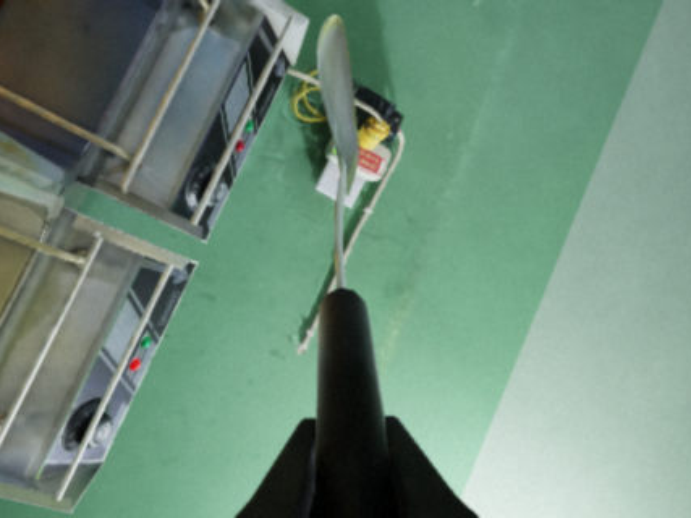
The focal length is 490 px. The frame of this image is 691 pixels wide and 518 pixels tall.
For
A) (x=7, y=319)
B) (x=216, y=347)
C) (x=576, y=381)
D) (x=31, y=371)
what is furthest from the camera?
(x=576, y=381)

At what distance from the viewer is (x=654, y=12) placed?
109.7 cm

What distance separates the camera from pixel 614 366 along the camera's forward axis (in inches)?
43.02

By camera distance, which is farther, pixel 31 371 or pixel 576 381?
pixel 576 381

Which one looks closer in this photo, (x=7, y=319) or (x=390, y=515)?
(x=390, y=515)

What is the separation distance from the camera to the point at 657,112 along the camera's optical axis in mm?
1110

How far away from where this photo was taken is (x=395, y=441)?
0.303ft

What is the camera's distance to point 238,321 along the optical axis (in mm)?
826

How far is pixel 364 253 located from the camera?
0.896 metres

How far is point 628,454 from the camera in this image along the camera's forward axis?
43.87 inches

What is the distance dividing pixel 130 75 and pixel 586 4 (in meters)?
0.974

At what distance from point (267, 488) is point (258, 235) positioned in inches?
30.40

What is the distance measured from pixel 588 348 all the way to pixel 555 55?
24.49 inches

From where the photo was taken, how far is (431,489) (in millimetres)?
75

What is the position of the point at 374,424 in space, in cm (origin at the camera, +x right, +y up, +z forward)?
(0.5, -3.1, 9.2)

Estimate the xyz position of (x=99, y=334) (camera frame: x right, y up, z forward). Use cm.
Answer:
(-24.3, -7.4, 47.8)

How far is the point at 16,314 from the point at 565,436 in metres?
1.037
